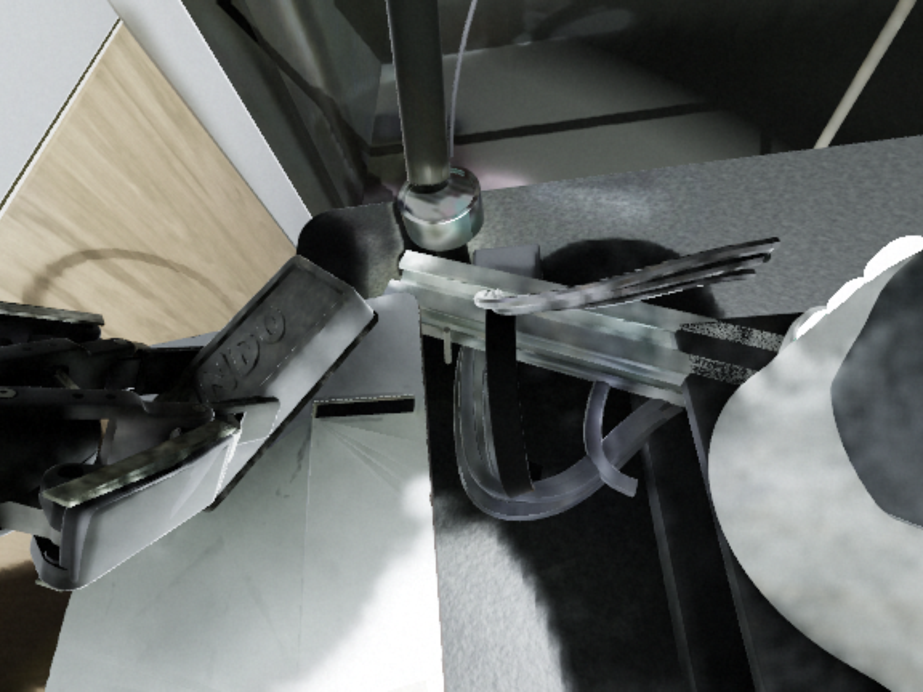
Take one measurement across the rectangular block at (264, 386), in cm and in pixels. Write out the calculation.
Real size: about 5.8 cm
Edges: (213, 336), (295, 416)
Size in pixels = sqrt((295 - 213)^2 + (416 - 336)^2) = 115 px
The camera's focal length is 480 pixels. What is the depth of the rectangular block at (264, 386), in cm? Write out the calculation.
Depth = focal length * real size / size in pixels = 480 * 5.8 / 115 = 24.2 cm
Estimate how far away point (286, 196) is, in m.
1.133
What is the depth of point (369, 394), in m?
0.271
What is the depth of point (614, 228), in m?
0.396
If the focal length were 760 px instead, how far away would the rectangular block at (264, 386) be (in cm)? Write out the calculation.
Depth = focal length * real size / size in pixels = 760 * 5.8 / 115 = 38.3 cm
